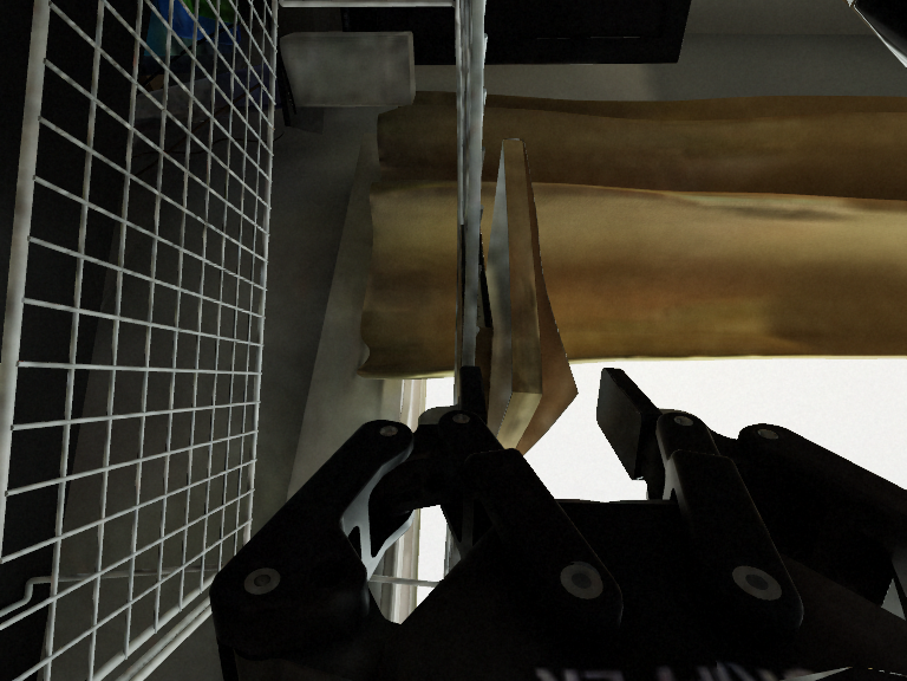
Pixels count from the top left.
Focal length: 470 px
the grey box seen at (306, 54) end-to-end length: 20.7 cm
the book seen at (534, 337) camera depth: 17.2 cm
